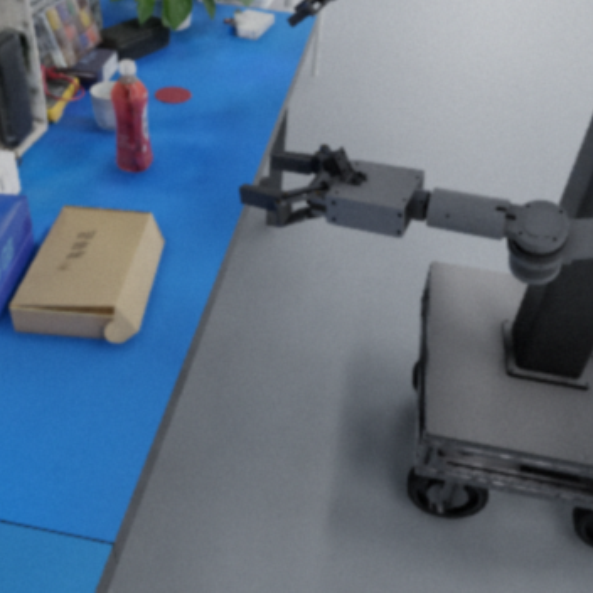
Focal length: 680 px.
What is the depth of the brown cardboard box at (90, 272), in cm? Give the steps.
Actual size ~ 18.5 cm
Endpoints: (30, 266), (152, 279)
Apparent size = sqrt((152 - 30)**2 + (279 - 266)**2) = 123 px
Depth = focal length * actual size / apparent size = 680 * 18.5 / 123 = 102.3 cm
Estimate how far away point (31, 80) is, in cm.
140.5
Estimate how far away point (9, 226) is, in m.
1.031
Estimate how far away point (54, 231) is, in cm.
110.9
